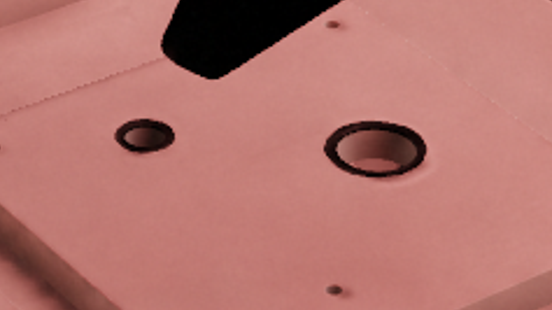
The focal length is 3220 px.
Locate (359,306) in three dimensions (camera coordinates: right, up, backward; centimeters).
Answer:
(1.7, -3.0, -63.9)

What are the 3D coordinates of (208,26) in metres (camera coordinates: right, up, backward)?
(-0.009, 0.018, -0.450)

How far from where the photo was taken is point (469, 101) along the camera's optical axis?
70.3cm

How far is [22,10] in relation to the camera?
743 mm

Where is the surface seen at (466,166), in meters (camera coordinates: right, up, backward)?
(0.040, -0.002, -0.682)

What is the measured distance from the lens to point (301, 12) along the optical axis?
456mm

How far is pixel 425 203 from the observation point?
0.670 m

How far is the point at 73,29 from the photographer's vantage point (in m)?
0.742

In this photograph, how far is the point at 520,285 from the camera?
0.648 meters

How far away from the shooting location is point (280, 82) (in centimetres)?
70.8

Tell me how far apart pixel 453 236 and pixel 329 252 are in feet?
0.086

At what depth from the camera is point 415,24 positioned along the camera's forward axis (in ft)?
2.451

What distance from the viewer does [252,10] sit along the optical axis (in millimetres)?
451
